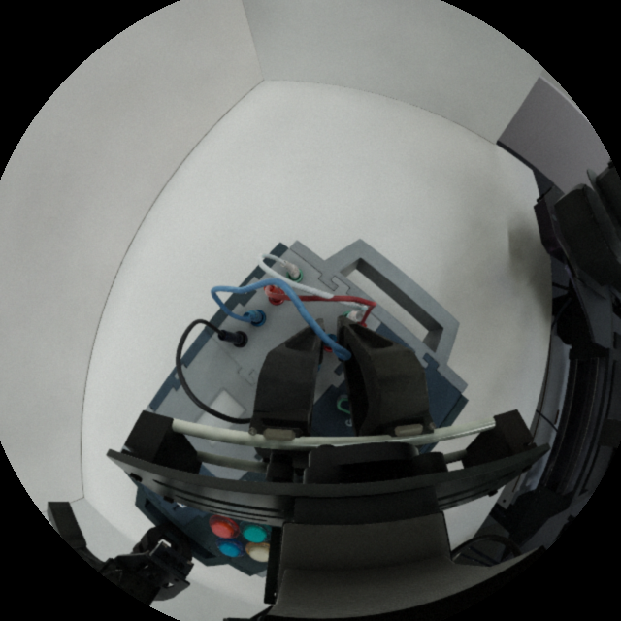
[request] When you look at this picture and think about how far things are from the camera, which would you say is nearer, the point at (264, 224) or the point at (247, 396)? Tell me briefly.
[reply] The point at (247, 396), by the look of it.
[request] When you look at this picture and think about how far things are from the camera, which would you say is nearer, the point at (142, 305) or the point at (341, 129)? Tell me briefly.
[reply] The point at (142, 305), by the look of it.
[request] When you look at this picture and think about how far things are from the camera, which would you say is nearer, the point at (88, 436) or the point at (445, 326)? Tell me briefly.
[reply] The point at (445, 326), by the look of it.
